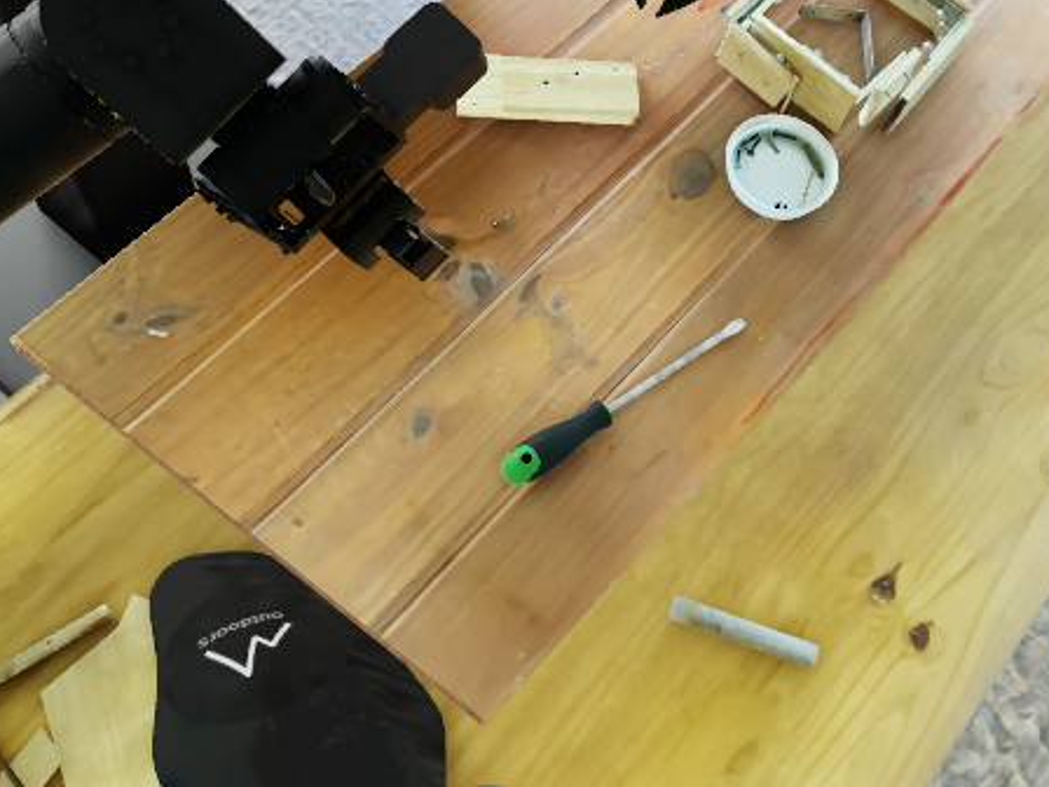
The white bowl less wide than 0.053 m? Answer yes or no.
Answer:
No.
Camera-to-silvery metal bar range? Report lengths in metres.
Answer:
1.077
